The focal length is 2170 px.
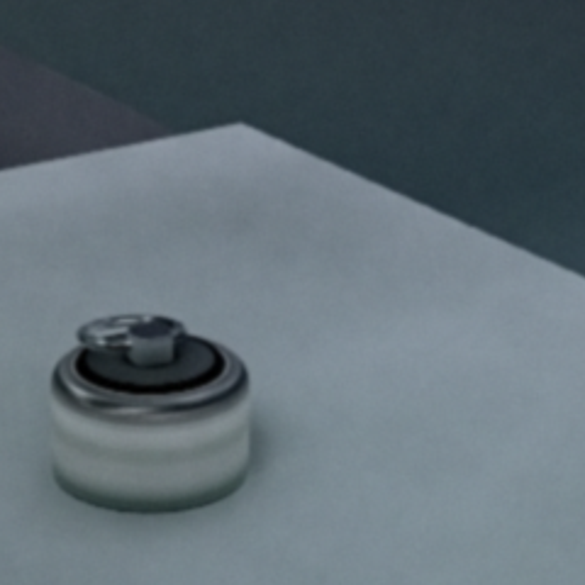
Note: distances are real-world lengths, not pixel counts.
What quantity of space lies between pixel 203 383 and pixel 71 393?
0.033 m

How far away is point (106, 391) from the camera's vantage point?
53.9 cm

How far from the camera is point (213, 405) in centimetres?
53.9

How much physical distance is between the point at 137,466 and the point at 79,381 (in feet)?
0.088

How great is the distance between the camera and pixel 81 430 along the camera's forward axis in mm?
540

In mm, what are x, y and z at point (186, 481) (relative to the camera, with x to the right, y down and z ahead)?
(-27, 47, 542)

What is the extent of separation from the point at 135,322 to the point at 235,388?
46 millimetres

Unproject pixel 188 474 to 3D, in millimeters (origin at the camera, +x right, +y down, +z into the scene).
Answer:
(-26, 45, 541)

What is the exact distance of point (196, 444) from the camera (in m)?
0.539

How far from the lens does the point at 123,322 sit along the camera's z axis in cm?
57.9

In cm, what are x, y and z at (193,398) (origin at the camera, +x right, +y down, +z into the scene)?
(-2.5, 2.6, 53.8)

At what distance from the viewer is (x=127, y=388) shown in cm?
53.8

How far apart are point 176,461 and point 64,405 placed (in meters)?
0.032

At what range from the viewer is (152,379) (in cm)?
54.2

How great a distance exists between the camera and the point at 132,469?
1.766 ft

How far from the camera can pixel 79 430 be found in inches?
21.30

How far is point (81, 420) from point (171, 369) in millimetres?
27
